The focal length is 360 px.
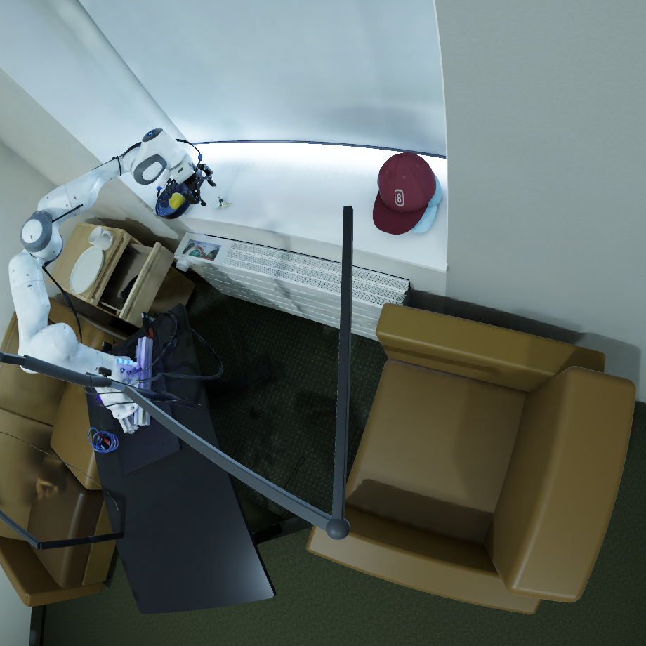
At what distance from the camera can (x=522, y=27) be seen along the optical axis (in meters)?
0.29

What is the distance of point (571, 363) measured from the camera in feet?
2.69

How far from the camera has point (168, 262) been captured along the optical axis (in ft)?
5.20

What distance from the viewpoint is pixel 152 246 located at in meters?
2.03

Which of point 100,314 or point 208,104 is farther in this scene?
point 100,314

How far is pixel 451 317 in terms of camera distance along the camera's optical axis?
974mm

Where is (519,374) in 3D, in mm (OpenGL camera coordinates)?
(563, -144, -915)

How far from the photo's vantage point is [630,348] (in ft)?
2.79

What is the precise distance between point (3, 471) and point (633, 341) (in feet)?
9.87

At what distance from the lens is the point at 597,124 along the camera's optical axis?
0.36 meters

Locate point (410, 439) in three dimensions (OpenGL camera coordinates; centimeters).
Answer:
(29.3, -38.8, -113.5)

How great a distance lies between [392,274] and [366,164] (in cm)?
39.6

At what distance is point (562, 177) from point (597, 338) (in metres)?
0.68

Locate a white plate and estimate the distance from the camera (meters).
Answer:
(80, 277), 1.519 meters

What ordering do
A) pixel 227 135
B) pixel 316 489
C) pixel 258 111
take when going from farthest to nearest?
pixel 316 489 → pixel 227 135 → pixel 258 111

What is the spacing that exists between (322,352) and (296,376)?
0.18m

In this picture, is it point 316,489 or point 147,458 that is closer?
point 147,458

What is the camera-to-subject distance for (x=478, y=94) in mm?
430
